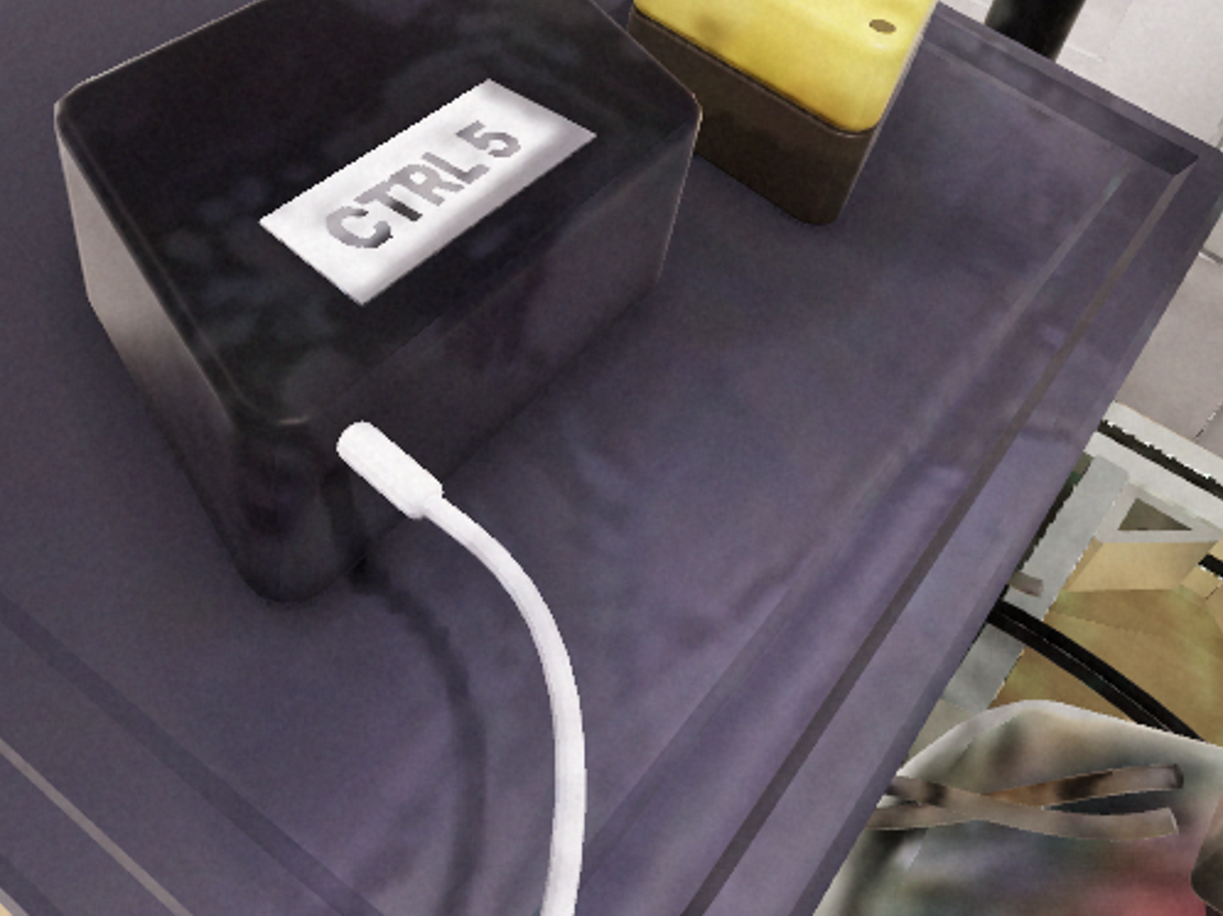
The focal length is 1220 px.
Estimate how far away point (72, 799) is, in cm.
20.1
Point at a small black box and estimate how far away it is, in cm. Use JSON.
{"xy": [433, 205], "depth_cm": 22.6}
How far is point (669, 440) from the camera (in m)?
0.26
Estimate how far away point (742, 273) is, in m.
0.30
